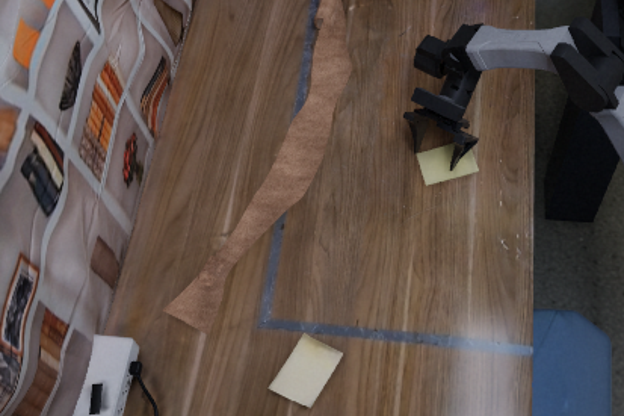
Does a 0.17 meters opening suffice to grasp the yellow sticky notes at [313, 375] across its width? Answer yes or no. Yes.
Which sits further from the lens, the yellow sticky notes at [313, 375] or the tan wrap? The tan wrap.
Find the distance between the tan wrap at [336, 68] and the white power box at [117, 378]. About 0.73 meters.
